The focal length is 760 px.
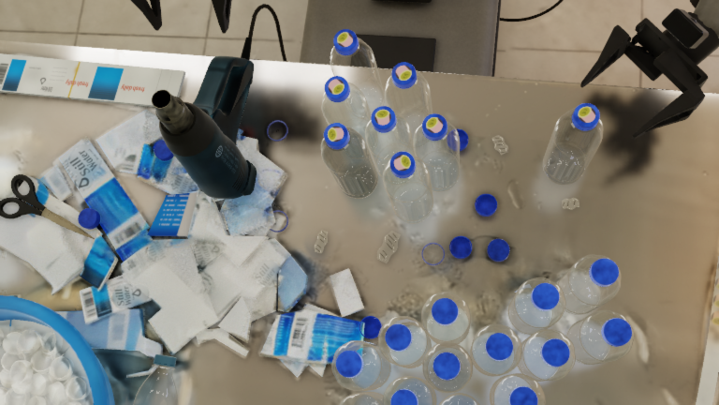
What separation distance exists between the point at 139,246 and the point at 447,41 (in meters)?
1.016

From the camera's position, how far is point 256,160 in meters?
1.083

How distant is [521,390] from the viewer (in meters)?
0.777

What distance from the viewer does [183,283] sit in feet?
3.442

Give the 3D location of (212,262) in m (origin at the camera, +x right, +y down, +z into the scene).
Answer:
(-0.202, 0.082, 1.052)

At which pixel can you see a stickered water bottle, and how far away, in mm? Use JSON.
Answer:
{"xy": [360, 182], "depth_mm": 976}

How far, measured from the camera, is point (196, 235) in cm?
105.9

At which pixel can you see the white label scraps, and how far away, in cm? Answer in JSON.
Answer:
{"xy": [246, 268], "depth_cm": 104.5}

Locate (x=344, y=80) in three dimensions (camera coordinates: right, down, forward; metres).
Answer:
(-0.018, -0.141, 0.881)

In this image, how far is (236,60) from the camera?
1022 mm

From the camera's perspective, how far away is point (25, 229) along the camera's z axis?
1.106 meters

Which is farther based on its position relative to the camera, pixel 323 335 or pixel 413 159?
pixel 323 335

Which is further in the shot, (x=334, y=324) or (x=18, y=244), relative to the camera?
(x=18, y=244)

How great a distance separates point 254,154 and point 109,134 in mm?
224

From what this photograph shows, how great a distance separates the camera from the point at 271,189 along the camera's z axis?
107.0cm

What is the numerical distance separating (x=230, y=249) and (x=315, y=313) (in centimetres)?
14.7

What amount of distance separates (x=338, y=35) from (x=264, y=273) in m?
0.343

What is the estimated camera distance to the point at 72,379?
3.227 ft

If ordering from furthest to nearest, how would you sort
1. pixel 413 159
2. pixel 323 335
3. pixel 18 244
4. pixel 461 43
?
pixel 461 43
pixel 18 244
pixel 323 335
pixel 413 159

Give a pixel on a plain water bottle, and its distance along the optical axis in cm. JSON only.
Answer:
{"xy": [445, 367], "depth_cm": 79.2}
